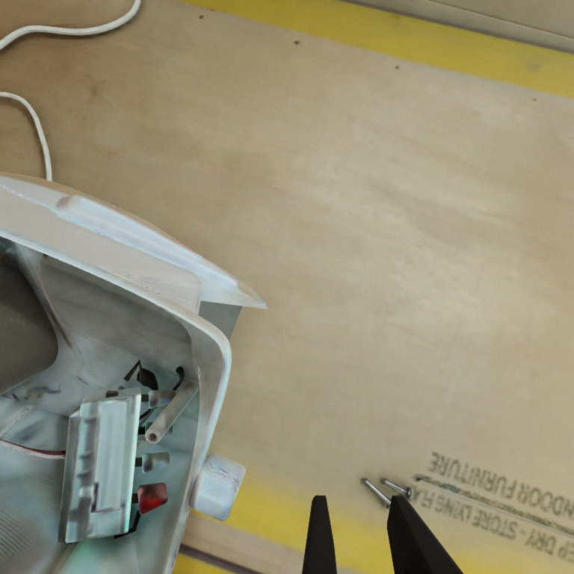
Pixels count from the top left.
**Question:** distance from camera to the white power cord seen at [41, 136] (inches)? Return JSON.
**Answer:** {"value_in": 10.7}

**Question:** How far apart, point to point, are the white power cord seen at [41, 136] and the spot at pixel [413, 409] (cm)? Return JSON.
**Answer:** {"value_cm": 34.3}

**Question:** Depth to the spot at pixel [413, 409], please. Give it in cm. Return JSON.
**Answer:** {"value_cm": 24.2}

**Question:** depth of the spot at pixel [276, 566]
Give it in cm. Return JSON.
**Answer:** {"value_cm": 22.3}

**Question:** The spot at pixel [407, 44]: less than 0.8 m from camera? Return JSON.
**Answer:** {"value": true}

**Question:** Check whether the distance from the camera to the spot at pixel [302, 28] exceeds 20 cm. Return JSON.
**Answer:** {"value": true}

